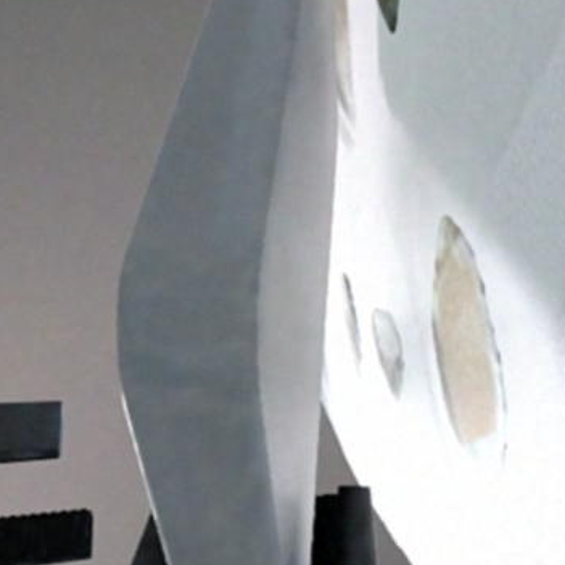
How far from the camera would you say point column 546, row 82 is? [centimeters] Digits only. 12
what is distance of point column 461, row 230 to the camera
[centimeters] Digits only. 17
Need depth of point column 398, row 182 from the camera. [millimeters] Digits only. 235
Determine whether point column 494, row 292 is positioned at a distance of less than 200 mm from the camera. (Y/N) Y
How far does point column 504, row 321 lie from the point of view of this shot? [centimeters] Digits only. 16
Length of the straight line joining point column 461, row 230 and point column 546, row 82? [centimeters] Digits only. 6
